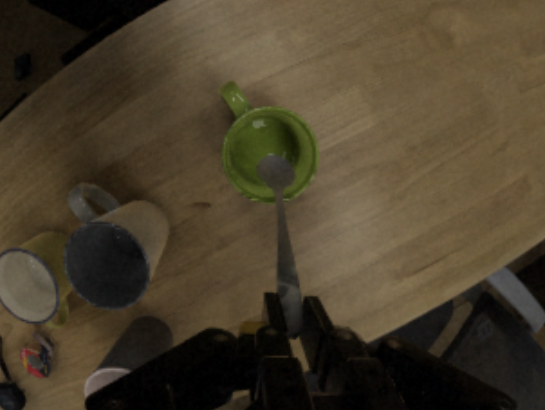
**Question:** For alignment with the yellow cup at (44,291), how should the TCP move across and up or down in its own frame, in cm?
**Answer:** Move the gripper 28.3 centimetres left and 9.4 centimetres down.

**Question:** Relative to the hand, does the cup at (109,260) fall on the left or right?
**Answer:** Left for the cup at (109,260).

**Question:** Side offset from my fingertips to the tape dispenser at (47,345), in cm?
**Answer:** Probably 30.5 centimetres left.

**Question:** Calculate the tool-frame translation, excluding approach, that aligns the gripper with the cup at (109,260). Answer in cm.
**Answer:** It's 16.6 centimetres left and 3.8 centimetres down.

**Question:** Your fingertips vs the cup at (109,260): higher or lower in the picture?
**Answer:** In the picture, the fingertips appear lower than the cup at (109,260).

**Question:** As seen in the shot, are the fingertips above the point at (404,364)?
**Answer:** Yes.

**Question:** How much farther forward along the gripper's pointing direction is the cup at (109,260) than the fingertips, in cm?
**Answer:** Around 19.5 centimetres forward.

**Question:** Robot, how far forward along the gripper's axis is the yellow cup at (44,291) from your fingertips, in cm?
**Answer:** It's 23.0 centimetres.

